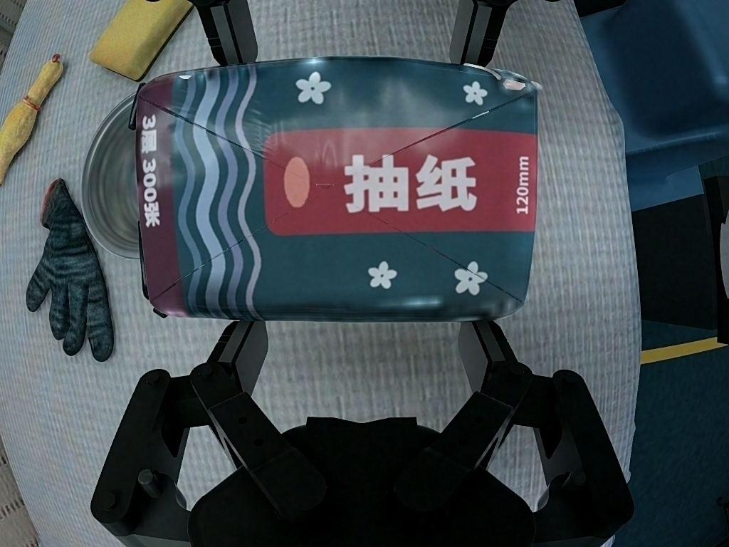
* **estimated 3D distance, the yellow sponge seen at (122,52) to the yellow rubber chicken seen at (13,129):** 160 mm
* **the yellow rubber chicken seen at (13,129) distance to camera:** 238 mm
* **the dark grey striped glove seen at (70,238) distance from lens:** 253 mm
